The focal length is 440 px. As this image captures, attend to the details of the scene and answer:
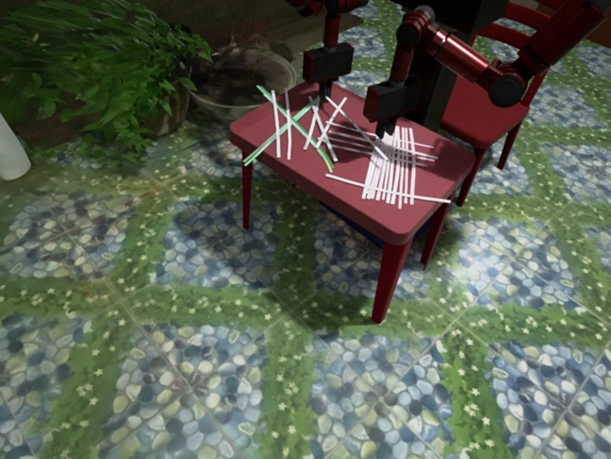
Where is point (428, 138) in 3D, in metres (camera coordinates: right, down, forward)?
(0.377, -0.278, 1.359)

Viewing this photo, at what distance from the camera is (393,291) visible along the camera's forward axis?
1387mm

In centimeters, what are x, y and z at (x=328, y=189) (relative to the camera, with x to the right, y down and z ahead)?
(6.1, -10.8, 118.3)

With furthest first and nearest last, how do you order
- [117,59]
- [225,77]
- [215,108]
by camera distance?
[225,77] > [215,108] > [117,59]

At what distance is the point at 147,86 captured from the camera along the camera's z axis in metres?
1.679

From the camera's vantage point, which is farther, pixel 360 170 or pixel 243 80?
pixel 243 80

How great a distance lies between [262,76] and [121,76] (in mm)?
712

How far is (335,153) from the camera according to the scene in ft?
4.207

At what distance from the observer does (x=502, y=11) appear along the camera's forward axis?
1.228 meters

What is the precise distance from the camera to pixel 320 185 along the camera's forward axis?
3.905ft

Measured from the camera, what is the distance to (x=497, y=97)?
1048mm

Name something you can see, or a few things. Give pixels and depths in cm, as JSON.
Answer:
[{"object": "potted green plant", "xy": [117, 79], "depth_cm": 165.5}, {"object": "white strip", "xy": [407, 195], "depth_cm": 118.1}]

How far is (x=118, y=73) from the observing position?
1728 millimetres

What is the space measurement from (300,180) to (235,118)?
97.1 cm

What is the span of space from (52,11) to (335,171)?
56.30 inches

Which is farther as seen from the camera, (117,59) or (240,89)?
(240,89)

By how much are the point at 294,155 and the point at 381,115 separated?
0.889 feet

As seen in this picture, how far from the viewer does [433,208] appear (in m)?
1.187
